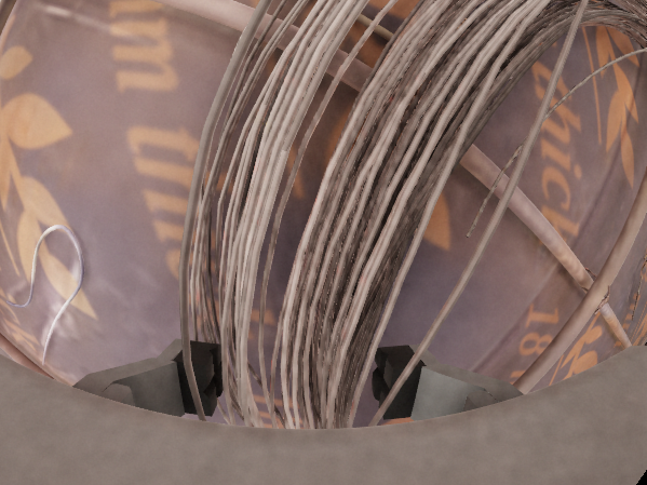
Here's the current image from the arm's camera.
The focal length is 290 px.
In the gripper frame, how far must I translate up or down so I'm aligned with the point at [2, 177]? Report lengths in millimetres.
73 mm up
Estimate the straight-line distance from the gripper tips to the point at [38, 338]. Report lengths in millimetres.
189 mm
How far am I from the point at [174, 73], measured at the fingertips? Report lengths in millimetres.
112 mm
The point at [2, 177] is on the left or the right of the end effector?
left
